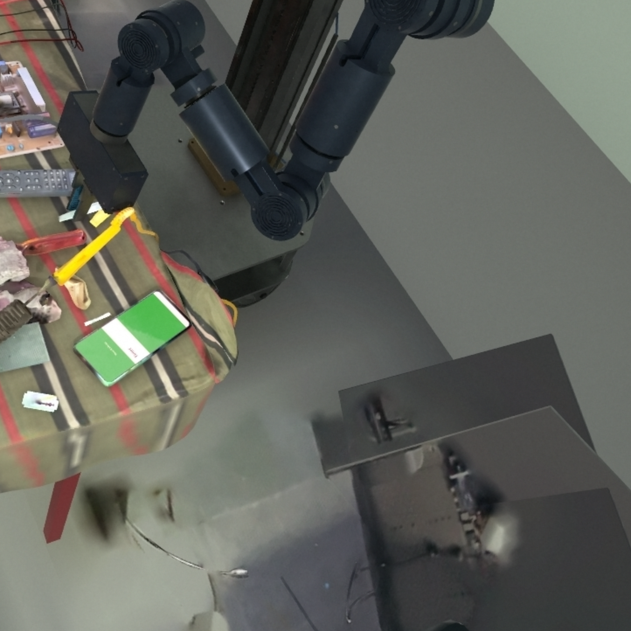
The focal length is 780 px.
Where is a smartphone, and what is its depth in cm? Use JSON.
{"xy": [116, 361], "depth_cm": 103.9}
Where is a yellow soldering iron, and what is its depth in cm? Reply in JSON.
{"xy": [103, 238], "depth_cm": 101.3}
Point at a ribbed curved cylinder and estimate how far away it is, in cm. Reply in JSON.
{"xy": [10, 342], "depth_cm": 101.4}
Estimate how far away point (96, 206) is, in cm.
117.7
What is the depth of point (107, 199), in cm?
104.3
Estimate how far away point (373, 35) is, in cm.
95.2
